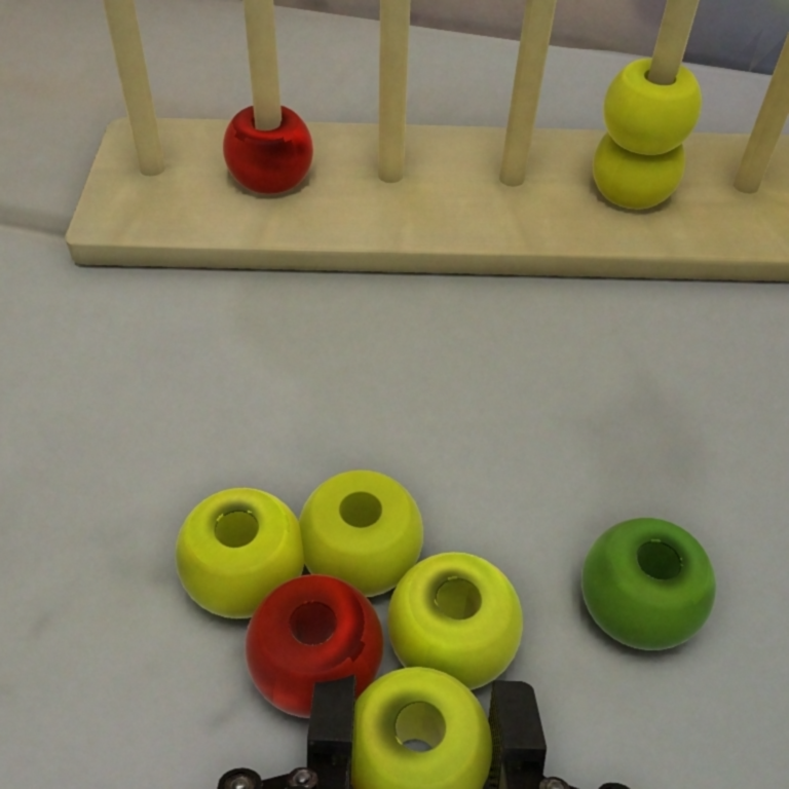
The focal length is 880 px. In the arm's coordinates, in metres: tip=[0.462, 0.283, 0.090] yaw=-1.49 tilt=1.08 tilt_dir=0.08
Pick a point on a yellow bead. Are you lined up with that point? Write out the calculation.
Yellow bead: at (673, 118)
Going straight down, the gripper lands at: (419, 742)
Gap right in the picture ≈ 0.070 m
Gap up in the picture ≈ 0.165 m
Picture right, in the arm's axes = (cos(yaw), sin(yaw)) = (cos(-1.49), sin(-1.49)) = (0.081, -0.997)
Picture up, in the arm's axes = (-sin(yaw), cos(yaw)) = (0.997, 0.081)
Move = gap right × picture right + gap up × picture up = 0.070 × (0.081, -0.997) + 0.165 × (0.997, 0.081) = (0.170, -0.056) m
Target = tip + move = (0.462, 0.283) + (0.170, -0.056) = (0.632, 0.227) m
Distance to move = √(0.170² + (-0.056)²) = 0.179 m
Lined up (within 0.02 m)? 0.179 ≥ 0.02, so no
